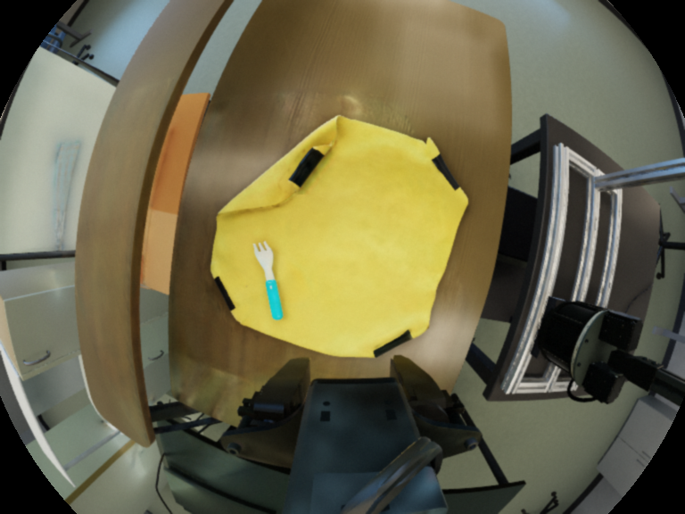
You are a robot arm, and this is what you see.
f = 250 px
> For this image, determine the depth of the yellow cloth at (369,188). Report lengths in inches.
11.5
> Would you say point (469,170) lies more than 5 in from where the camera is? (yes/no)
yes
> Depth to the fork at (270,286), please. Report lengths in inches.
11.6
> How far do you reckon the fork at (270,286) is from point (78,233)? Report lengths in inches.
10.4
> Based on this photo, what's the distance between the yellow cloth at (369,188) and point (469,170)? Report lengths in inches.
5.3
> Estimate the real-world distance between point (406,14) and point (292,62). Report lengths in inches.
8.2
